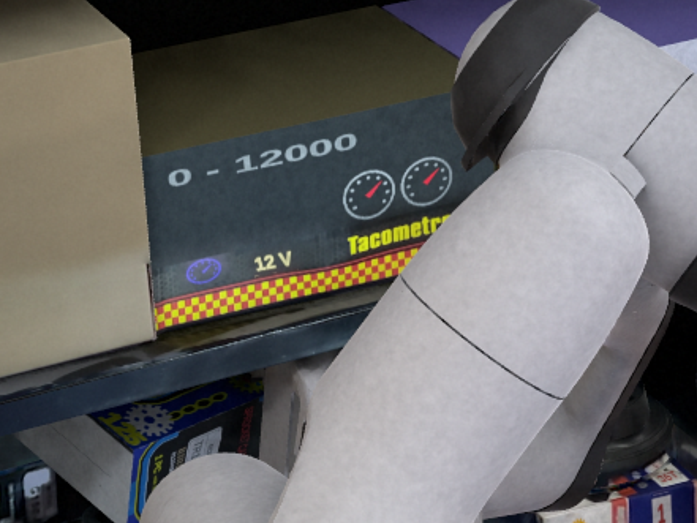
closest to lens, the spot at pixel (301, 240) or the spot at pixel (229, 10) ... The spot at pixel (301, 240)
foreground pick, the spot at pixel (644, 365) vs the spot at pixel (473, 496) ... The spot at pixel (473, 496)
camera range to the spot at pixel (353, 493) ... 5.1 ft
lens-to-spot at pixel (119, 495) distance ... 6.9 ft
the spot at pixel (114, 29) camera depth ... 6.4 ft
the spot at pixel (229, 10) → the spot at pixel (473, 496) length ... 3.0 ft
